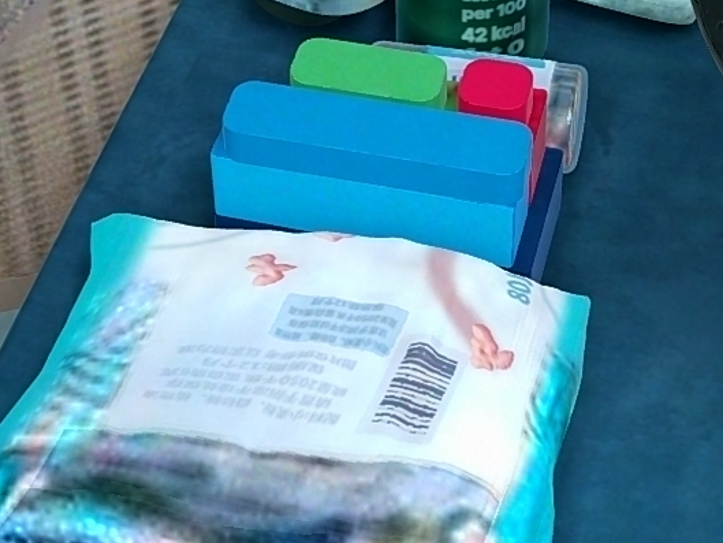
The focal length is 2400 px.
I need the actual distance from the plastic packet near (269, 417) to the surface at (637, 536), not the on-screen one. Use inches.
5
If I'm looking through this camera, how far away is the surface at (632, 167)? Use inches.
38
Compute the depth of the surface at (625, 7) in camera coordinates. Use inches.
40
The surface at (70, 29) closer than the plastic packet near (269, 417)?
no
